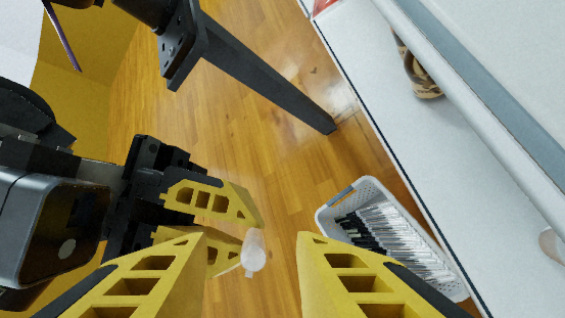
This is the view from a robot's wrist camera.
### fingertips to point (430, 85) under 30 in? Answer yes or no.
Yes

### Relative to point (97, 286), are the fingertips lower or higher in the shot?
Higher

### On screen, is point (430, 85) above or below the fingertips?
Above

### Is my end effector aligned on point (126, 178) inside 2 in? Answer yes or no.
No

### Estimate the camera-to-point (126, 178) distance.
5.7 in

